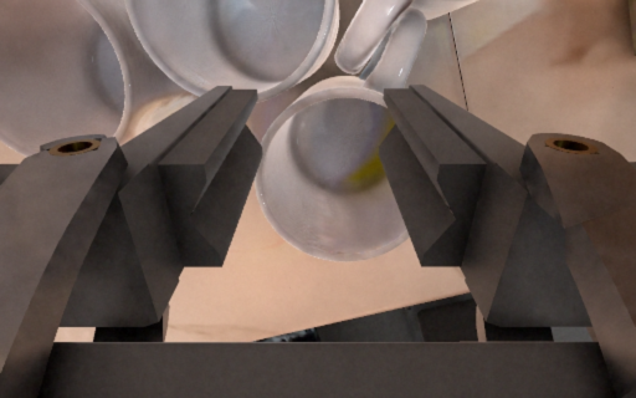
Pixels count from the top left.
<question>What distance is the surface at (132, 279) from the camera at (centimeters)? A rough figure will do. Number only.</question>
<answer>5</answer>
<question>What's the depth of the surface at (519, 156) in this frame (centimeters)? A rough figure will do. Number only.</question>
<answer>6</answer>
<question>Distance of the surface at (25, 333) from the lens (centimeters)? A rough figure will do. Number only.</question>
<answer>2</answer>
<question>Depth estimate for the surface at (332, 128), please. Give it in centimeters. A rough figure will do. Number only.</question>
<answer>23</answer>
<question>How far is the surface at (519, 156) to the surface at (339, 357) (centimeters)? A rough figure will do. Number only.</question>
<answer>5</answer>
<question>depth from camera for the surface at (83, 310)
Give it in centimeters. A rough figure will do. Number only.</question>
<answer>5</answer>
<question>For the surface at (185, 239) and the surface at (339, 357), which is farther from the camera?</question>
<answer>surface at (185, 239)</answer>
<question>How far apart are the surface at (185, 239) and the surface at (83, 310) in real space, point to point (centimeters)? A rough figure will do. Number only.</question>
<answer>2</answer>
